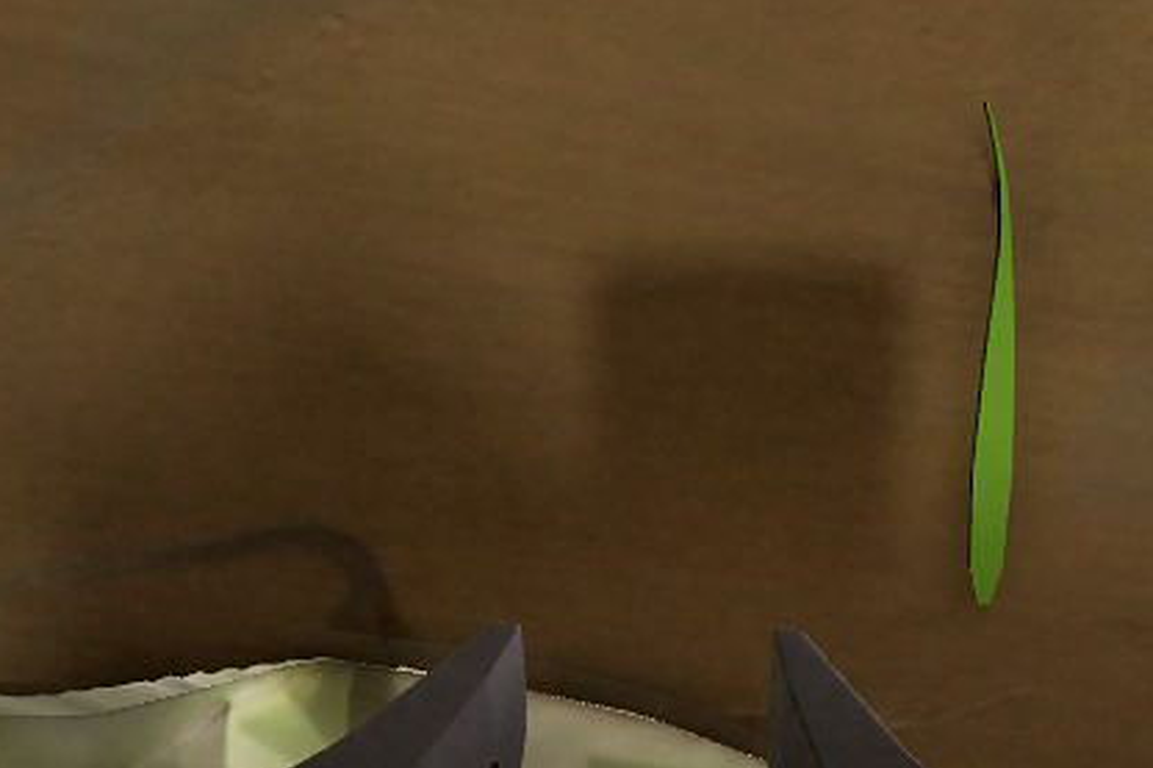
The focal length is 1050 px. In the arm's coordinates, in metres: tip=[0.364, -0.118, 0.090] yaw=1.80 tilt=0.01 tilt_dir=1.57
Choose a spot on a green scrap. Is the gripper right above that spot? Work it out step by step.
Green scrap: at (988, 450)
Going straight down, the gripper lands at: (664, 436)
Gap right in the image ≈ 0.049 m
Gap up in the image ≈ 0.000 m
Image right, in the arm's axes = (cos(yaw), sin(yaw)) = (cos(1.80), sin(1.80)) = (-0.227, 0.974)
Image up, in the arm's axes = (-sin(yaw), cos(yaw)) = (-0.974, -0.227)
Move = gap right × image right + gap up × image up = 0.049 × (-0.227, 0.974) + 0.000 × (-0.974, -0.227) = (-0.011, 0.048) m
Goal = tip + move = (0.364, -0.118) + (-0.011, 0.048) = (0.353, -0.070) m
Distance to move = √((-0.011)² + 0.048²) = 0.049 m
Lined up (within 0.02 m)? 0.049 ≥ 0.02, so no
